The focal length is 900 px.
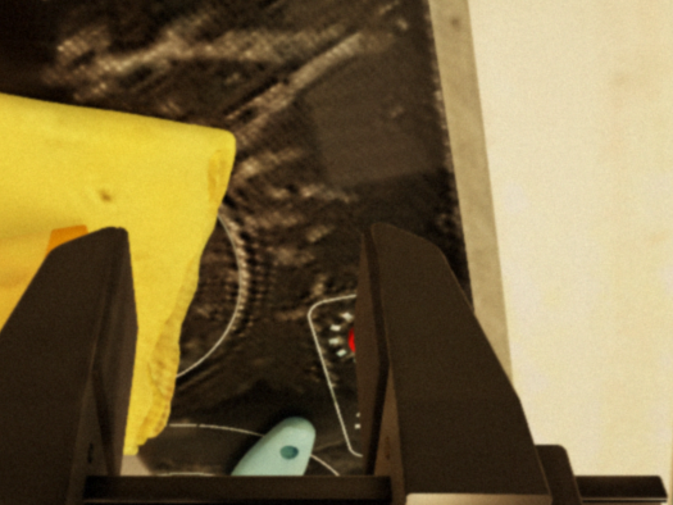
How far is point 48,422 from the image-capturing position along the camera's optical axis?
0.10 m

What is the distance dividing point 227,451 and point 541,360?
0.09 meters

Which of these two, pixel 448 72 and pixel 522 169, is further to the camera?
pixel 522 169

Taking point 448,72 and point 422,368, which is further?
point 448,72

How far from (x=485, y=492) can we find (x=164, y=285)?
119mm

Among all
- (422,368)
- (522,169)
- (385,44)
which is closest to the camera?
(422,368)

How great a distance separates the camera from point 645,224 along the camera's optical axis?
21.7 cm

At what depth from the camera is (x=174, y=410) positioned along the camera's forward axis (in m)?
0.25

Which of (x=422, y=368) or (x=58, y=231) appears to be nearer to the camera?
(x=422, y=368)

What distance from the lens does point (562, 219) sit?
21.4cm

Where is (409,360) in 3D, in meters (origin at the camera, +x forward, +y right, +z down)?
(0.111, 0.009, 0.013)

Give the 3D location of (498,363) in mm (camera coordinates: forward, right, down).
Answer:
(112, 19, 13)

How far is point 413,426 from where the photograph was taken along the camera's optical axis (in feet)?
0.34

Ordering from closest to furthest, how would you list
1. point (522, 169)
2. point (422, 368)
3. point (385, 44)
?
point (422, 368)
point (385, 44)
point (522, 169)

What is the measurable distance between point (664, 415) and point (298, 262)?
125 mm

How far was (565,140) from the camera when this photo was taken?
198mm

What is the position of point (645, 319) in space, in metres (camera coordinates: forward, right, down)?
(0.240, 0.079, 0.017)

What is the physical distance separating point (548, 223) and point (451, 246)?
23 millimetres

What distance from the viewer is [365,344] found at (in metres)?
0.13

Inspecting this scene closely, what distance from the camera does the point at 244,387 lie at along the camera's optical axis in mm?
243

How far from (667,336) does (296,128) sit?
0.12 meters

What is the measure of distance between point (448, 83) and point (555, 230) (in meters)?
0.05

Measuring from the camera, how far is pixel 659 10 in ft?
0.58
